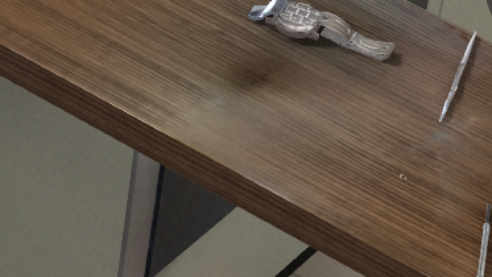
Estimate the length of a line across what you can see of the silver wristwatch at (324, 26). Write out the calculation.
Actual size ≈ 13.6 cm
Edge pixels: (252, 8), (395, 45)
Apparent size = √((395 - 252)² + (45 - 8)²) = 148 px
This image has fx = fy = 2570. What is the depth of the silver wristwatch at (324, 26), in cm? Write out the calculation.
Distance = focal length · actual size / apparent size = 2570 · 13.6 / 148 = 236.2 cm
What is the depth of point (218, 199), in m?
3.071
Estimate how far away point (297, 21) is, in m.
2.339
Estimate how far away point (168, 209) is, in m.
2.959
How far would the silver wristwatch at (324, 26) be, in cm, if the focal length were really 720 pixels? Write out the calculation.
Distance = focal length · actual size / apparent size = 720 · 13.6 / 148 = 66.2 cm
